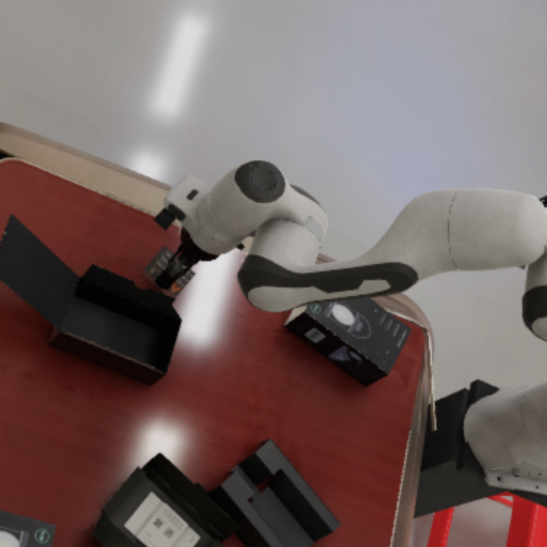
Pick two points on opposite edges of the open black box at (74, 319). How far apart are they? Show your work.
Actual span ≈ 15.1 cm
Opposite edges: (59, 349), (102, 267)
Apparent span = √((102 − 59)² + (349 − 267)²) = 93 px
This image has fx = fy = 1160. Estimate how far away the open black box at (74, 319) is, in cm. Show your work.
Depth = focal length × actual span ÷ apparent span = 1160 × 15.1 ÷ 93 = 188.3 cm
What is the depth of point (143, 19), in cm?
302.9
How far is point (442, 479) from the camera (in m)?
2.105
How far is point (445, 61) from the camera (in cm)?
336.1
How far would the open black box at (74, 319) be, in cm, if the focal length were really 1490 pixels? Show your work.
Depth = focal length × actual span ÷ apparent span = 1490 × 15.1 ÷ 93 = 241.9 cm
